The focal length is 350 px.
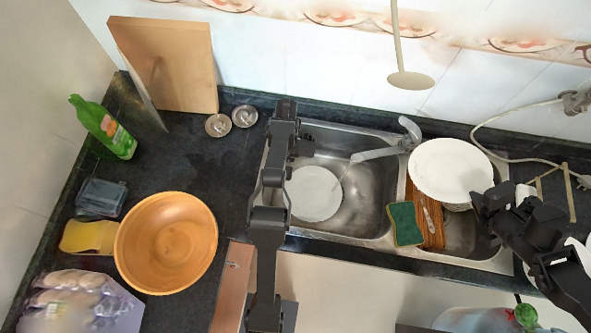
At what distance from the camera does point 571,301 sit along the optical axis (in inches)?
23.79

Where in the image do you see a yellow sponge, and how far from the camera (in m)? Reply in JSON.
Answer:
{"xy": [72, 242], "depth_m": 0.941}

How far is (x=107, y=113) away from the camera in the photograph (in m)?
0.914

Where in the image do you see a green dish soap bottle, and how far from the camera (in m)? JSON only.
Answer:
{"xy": [117, 141], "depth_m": 0.983}

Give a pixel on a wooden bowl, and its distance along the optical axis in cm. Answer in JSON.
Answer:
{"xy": [162, 227], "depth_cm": 97.1}

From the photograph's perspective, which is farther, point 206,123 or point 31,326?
point 206,123

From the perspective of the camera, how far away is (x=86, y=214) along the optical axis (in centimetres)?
101.1

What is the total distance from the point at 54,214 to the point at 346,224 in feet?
2.769

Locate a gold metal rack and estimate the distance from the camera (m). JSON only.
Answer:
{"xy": [565, 168], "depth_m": 0.876}

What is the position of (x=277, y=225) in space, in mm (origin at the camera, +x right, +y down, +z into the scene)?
(-34, 110, 659)

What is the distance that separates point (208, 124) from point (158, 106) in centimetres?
17.2

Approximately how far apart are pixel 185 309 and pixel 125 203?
354mm

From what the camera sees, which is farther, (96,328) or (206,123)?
(206,123)

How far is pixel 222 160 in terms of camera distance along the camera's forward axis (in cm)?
107.4

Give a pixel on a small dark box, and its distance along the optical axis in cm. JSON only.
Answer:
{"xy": [91, 197], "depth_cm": 100.0}

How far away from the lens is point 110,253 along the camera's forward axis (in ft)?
3.067

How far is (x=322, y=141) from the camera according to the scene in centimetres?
118.9

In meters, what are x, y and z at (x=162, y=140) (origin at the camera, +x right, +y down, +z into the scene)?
(-0.415, -0.082, 1.099)

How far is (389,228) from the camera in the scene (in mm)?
1025

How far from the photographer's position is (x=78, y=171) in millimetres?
982

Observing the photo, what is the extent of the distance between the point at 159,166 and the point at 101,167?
0.575 ft

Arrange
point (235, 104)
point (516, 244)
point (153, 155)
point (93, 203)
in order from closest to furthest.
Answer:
1. point (516, 244)
2. point (93, 203)
3. point (153, 155)
4. point (235, 104)

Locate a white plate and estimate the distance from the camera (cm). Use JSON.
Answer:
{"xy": [439, 179], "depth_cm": 88.2}
